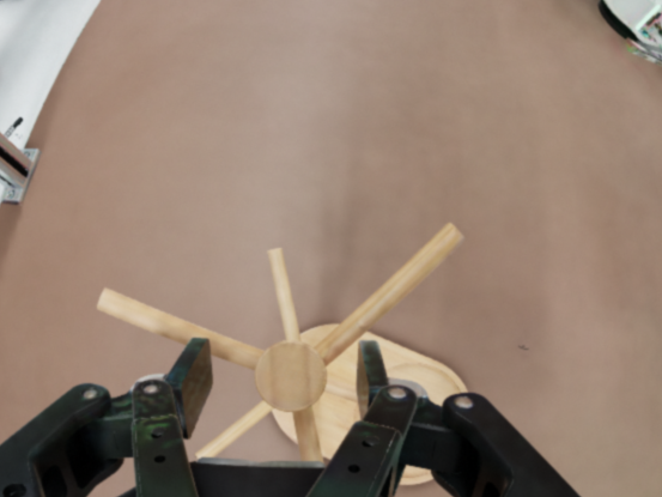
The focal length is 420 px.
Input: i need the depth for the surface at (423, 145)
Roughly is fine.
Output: around 50 centimetres
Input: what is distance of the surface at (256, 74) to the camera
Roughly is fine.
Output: around 53 centimetres
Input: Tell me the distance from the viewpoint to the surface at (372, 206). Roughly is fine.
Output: around 47 centimetres
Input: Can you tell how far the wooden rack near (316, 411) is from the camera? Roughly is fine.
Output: around 39 centimetres
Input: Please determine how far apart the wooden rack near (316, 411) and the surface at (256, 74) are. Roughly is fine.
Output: around 42 centimetres
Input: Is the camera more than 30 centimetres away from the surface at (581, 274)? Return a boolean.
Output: true
